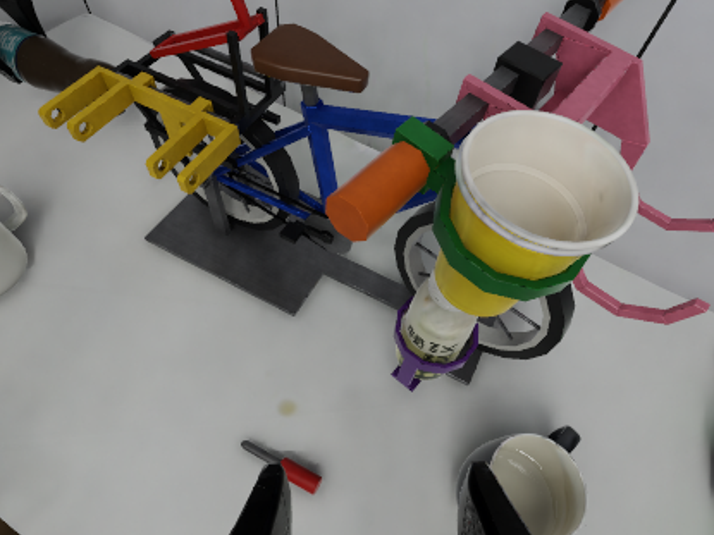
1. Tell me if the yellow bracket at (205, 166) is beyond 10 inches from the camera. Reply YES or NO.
YES
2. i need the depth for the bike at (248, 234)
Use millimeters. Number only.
559
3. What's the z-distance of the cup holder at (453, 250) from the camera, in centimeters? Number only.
20.3
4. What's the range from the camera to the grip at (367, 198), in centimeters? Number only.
19.8
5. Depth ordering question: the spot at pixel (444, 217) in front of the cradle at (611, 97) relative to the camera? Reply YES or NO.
YES
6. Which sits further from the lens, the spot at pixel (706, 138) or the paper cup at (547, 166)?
spot at pixel (706, 138)
